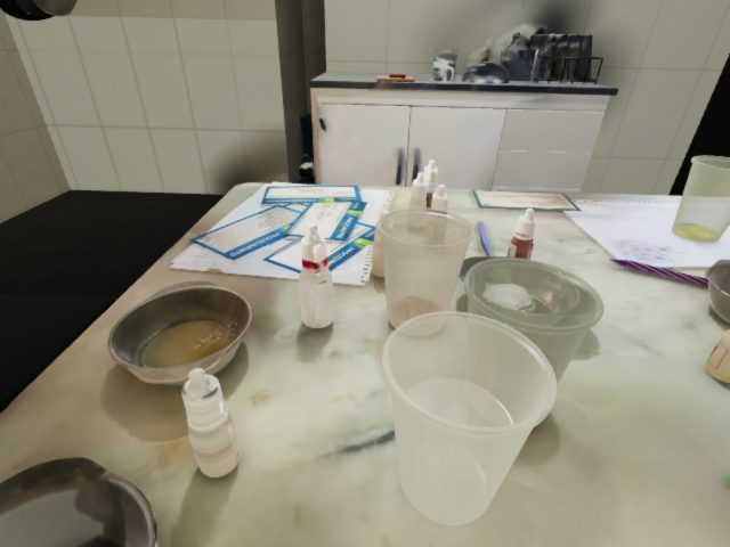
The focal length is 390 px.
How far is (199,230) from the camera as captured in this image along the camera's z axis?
47.0cm

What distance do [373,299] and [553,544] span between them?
0.214 m

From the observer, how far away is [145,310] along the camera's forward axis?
0.290m

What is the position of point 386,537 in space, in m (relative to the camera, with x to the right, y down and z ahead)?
(0.010, 0.123, 0.183)

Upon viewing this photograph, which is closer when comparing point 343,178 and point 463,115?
point 463,115

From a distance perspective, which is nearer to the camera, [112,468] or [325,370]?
[112,468]

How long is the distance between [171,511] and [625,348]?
321mm

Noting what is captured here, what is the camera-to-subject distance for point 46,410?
0.788 feet

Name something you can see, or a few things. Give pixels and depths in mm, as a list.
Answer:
- instruction card (537,201): 574 mm
- steel bowl (186,319): 309 mm

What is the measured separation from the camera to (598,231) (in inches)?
19.09

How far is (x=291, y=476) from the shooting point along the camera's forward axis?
207 millimetres

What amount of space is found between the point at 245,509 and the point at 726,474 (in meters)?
0.256

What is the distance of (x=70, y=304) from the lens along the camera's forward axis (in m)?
0.874

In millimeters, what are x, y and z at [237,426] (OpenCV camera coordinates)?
(-76, 92, 233)

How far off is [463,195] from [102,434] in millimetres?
526

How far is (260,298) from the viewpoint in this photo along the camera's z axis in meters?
0.350

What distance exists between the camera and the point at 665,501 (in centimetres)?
20.0
